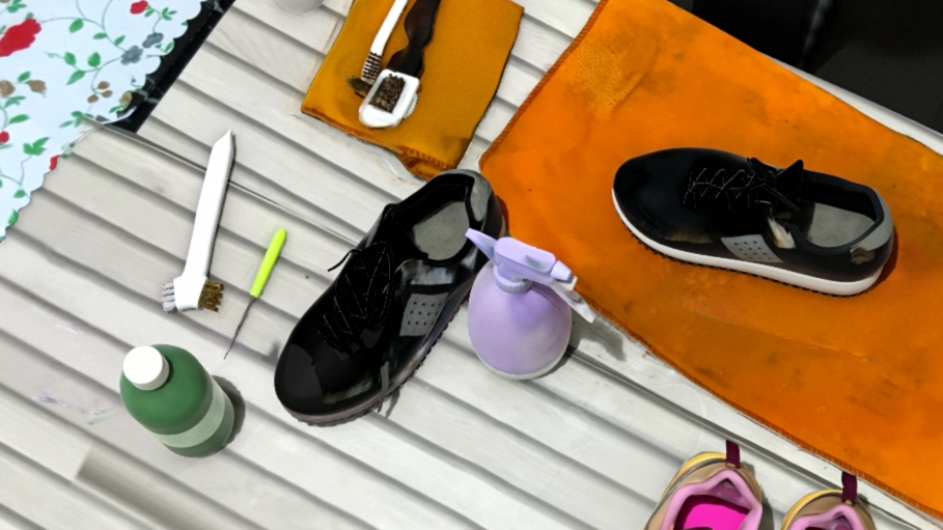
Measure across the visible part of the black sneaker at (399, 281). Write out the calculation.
Actual span: about 24.2 cm
Edges: (301, 420), (477, 172)
Span in pixels = sqrt((477 - 301)^2 + (420 - 172)^2) = 304 px
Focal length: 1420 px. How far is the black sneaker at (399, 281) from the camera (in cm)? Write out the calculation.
Distance = focal length * actual span / span in pixels = 1420 * 24.2 / 304 = 113.0 cm
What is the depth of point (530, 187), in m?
1.221
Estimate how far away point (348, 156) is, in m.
1.237
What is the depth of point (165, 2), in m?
1.282
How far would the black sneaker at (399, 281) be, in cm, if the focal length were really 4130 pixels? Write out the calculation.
Distance = focal length * actual span / span in pixels = 4130 * 24.2 / 304 = 328.8 cm
